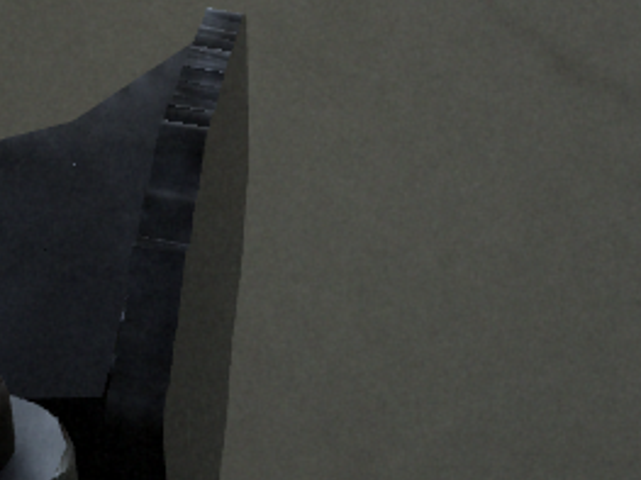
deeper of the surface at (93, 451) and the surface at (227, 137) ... The surface at (227, 137).
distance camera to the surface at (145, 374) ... 0.079 m.
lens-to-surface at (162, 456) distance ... 0.076 m.
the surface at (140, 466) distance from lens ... 0.077 m.
